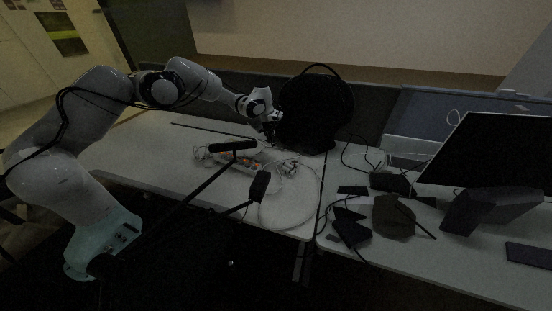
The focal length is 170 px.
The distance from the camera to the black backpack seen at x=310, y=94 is 94.2 cm.
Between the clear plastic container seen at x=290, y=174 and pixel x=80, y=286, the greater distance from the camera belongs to the clear plastic container seen at x=290, y=174.
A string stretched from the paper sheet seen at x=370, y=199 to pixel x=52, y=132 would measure 113.0 cm.
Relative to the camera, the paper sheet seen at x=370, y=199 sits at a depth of 85.8 cm.
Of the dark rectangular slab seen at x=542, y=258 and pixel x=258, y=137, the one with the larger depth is pixel x=258, y=137.
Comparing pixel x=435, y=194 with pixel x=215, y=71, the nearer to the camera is pixel x=435, y=194.
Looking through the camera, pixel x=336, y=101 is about 93.9 cm away.
